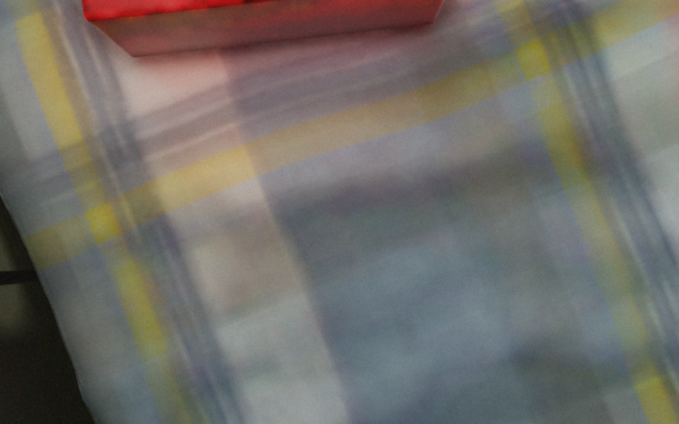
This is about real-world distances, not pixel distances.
distance between the point at (427,147) and the point at (421,371)	4 centimetres
point-to-point distance the point at (601,176)–the point at (382,49)	5 centimetres
the point at (267,289) camera depth	15 centimetres
the point at (421,371) depth (from camera)	15 centimetres
the point at (594,361) range from camera	15 centimetres
Euclidean the point at (115,90)–the point at (594,361)	11 centimetres
